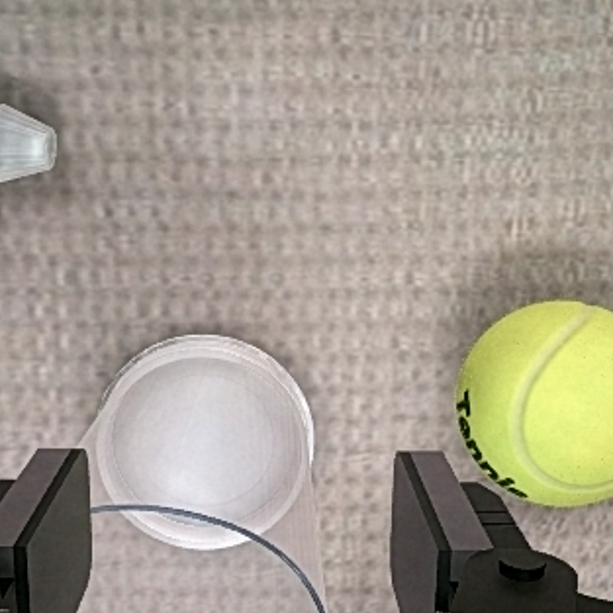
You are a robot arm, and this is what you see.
Query: So is the surface at (565, 355) further from the camera than 400 mm, would you say? Return a boolean.
Result: false
Query: Roughly how far is the surface at (565, 355) from the surface at (486, 568) in the actual scene?
Result: about 194 mm
Query: Need depth of the surface at (424, 566) from the camera.
Result: about 125 mm
